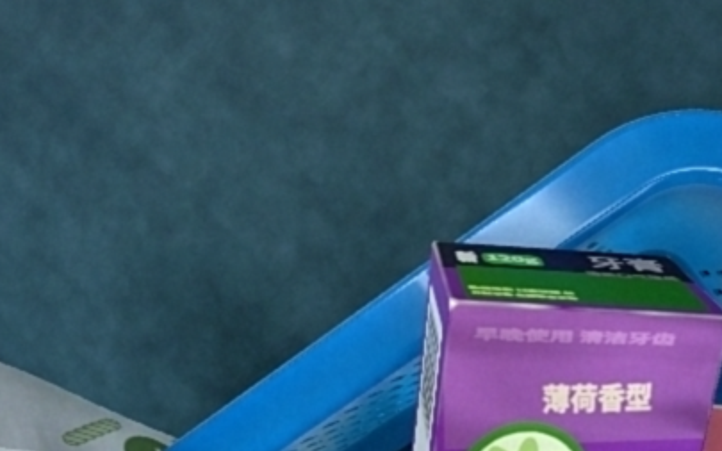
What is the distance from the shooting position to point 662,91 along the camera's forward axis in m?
0.294

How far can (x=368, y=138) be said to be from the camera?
321 mm

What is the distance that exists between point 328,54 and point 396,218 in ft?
0.208

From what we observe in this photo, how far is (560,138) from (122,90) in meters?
0.165

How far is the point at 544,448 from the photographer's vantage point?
0.570 ft

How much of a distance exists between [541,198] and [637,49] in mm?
118

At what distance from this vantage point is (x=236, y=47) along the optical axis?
0.331m

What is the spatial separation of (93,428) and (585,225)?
132 millimetres

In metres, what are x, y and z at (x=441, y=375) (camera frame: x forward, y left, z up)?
(0.169, -0.016, -0.029)

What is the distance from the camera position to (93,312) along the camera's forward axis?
0.355 m

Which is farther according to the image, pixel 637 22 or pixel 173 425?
pixel 173 425

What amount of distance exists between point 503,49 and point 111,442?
0.589 ft

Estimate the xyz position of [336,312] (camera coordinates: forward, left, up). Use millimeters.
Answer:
(329, 9, -32)

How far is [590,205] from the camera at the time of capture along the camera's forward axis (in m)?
0.199

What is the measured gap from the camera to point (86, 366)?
1.173 ft

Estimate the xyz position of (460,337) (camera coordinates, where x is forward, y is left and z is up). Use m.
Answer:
(0.167, -0.019, -0.021)

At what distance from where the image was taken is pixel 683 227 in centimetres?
24.6

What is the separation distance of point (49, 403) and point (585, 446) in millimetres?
135

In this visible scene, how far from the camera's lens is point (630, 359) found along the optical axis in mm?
169
